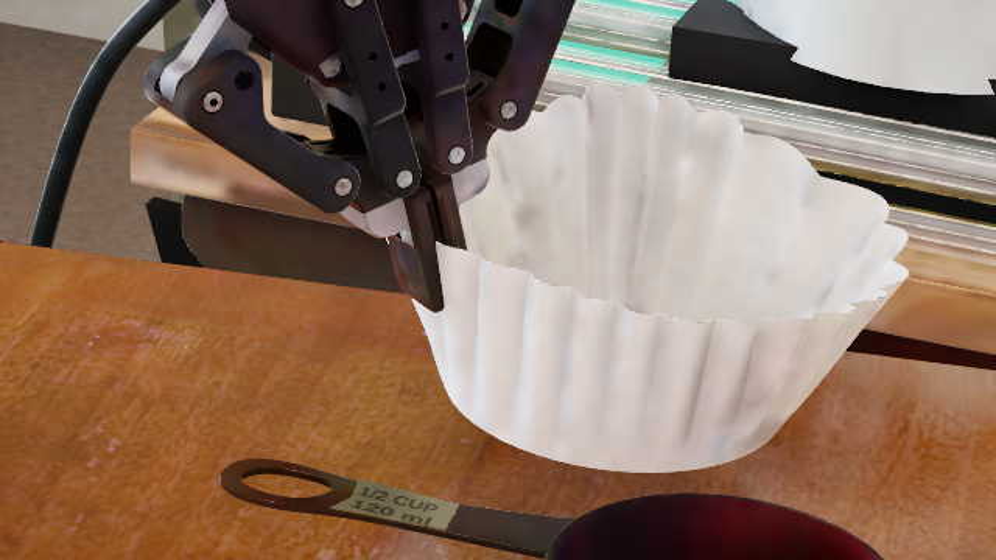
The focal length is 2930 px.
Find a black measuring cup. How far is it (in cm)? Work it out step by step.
Pixel: (760, 531)
Edge pixels: (231, 495), (868, 545)
Size in pixels = sqrt((868 - 231)^2 + (545 - 495)^2) = 639 px
Actual size ≈ 16.0 cm
Distance from the camera = focal length * actual size / size in pixels = 2930 * 16.0 / 639 = 73.4 cm
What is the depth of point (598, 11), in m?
1.194
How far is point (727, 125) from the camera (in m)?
0.893
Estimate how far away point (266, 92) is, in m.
1.218
